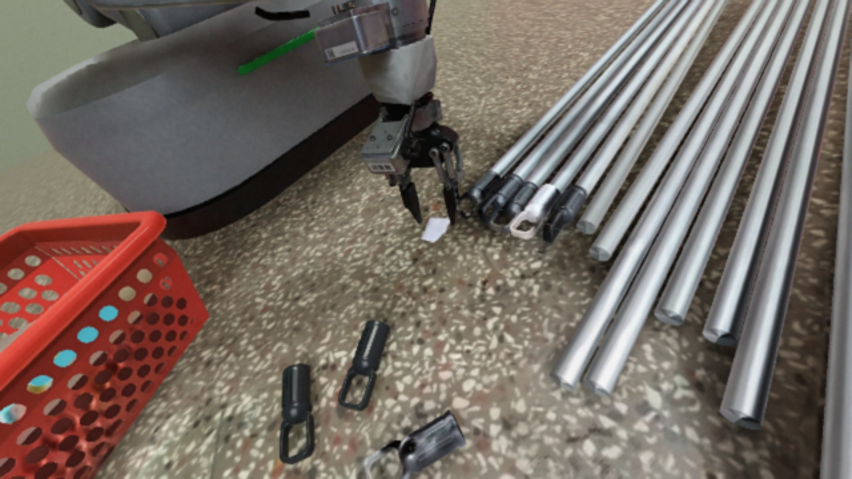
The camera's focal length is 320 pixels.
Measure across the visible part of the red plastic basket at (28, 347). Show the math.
True span ≈ 26.3 cm
Opposite edges: (104, 215), (104, 462)
Apparent span = 462 − 215 = 247 px
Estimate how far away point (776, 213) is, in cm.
31.0
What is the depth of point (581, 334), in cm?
27.3
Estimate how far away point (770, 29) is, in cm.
53.3
